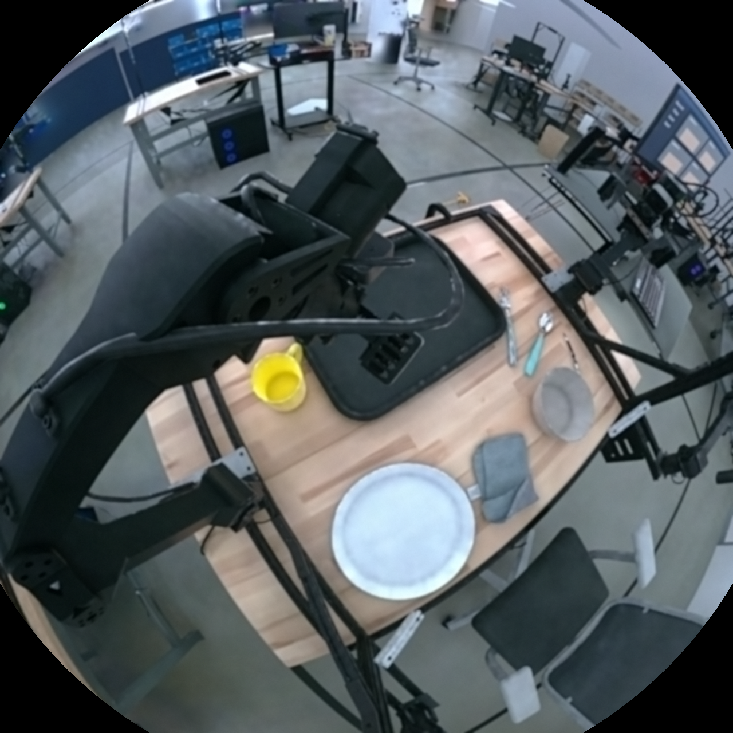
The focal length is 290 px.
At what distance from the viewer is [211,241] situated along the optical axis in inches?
3.38

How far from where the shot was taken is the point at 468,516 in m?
0.47

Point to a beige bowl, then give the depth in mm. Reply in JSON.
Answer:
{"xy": [573, 413], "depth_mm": 571}

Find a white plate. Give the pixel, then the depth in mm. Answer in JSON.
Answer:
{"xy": [387, 556], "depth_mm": 456}

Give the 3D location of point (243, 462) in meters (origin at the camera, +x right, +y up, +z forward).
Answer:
(-0.220, -0.172, 0.475)

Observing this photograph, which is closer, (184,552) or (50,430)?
(50,430)

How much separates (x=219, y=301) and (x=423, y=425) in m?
0.50

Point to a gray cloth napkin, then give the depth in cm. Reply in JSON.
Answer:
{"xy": [506, 476], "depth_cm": 52.0}

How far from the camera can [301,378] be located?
46.9 cm

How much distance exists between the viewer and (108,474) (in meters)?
1.13

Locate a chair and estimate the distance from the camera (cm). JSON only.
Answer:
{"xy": [525, 635], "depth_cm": 59.1}

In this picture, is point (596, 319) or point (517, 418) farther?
point (596, 319)

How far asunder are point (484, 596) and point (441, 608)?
237 millimetres

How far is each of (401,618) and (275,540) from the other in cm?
28.7

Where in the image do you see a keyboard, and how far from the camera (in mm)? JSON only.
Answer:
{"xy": [644, 287], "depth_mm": 709}

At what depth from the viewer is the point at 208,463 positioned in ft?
1.60

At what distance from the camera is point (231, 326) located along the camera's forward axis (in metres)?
0.09

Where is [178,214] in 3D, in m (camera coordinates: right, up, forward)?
(-0.076, 0.062, 0.091)

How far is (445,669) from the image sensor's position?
3.026 ft

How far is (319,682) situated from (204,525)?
156.1cm

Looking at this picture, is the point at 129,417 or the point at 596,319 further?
the point at 596,319

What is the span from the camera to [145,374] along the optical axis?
0.09 metres

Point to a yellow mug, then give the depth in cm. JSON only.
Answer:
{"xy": [273, 385], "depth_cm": 54.8}
